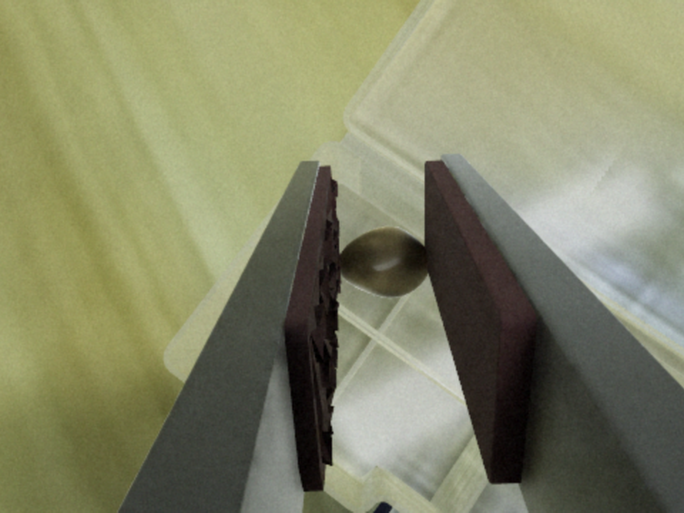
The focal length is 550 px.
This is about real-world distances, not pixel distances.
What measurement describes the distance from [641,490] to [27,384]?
15.5 centimetres

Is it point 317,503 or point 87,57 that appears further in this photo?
point 87,57

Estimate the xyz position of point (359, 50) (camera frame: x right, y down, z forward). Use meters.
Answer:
(0.005, -0.060, 0.158)

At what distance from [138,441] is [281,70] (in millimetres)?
108

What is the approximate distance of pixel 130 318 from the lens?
14.8cm

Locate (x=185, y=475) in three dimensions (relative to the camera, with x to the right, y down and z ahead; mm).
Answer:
(-9, 12, 31)

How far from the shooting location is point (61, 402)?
145 mm

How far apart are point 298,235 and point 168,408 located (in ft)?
0.324

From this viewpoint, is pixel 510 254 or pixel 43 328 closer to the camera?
pixel 510 254

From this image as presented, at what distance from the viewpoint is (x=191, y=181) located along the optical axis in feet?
0.504

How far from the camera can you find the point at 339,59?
158 millimetres

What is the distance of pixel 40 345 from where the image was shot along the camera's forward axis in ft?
0.484

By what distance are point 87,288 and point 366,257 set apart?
0.091 metres

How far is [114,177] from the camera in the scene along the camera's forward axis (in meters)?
0.155

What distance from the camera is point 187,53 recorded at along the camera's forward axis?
0.161m

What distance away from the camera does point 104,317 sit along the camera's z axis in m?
0.148

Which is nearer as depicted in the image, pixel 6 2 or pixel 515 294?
pixel 515 294
